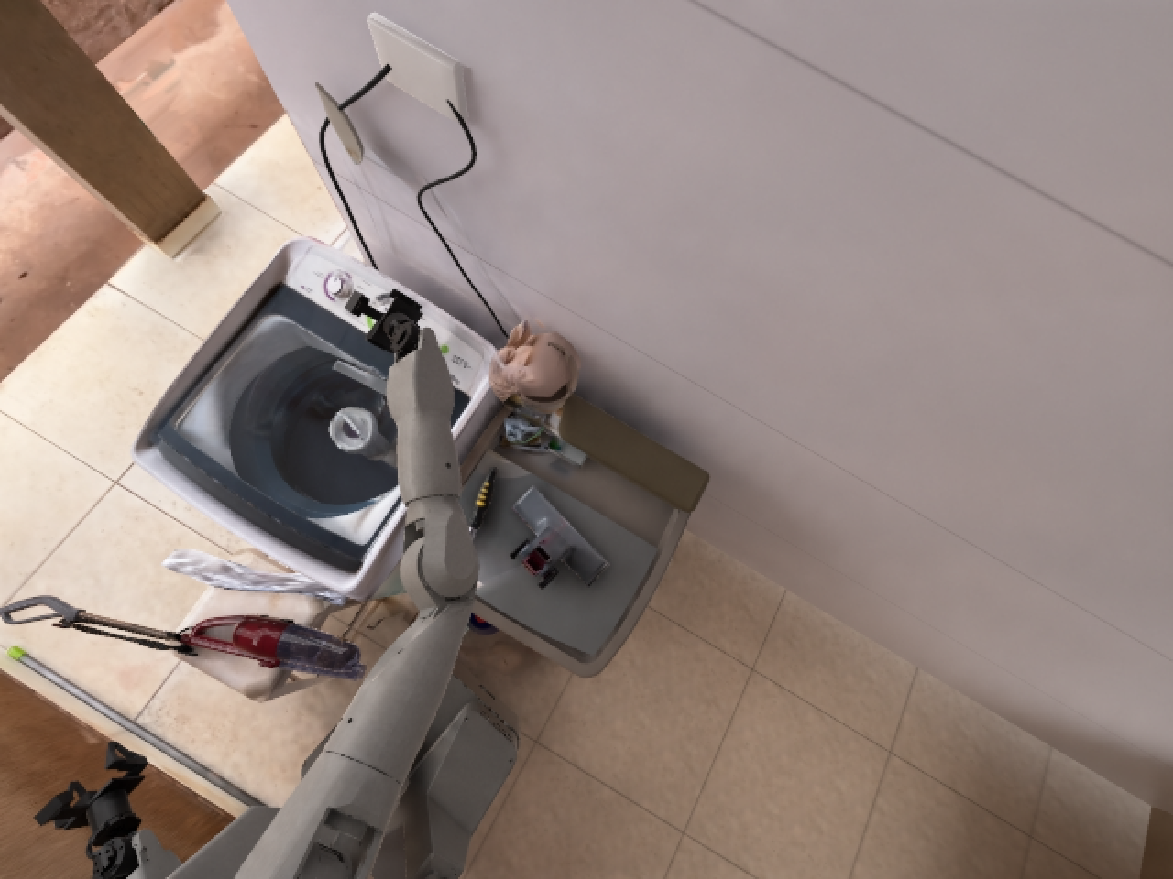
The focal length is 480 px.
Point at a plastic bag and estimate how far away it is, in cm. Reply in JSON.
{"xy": [250, 579], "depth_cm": 137.3}
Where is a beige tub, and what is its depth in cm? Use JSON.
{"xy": [534, 403], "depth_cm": 103.5}
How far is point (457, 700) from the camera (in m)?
1.580
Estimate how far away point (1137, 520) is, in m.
0.661
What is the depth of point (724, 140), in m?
0.502
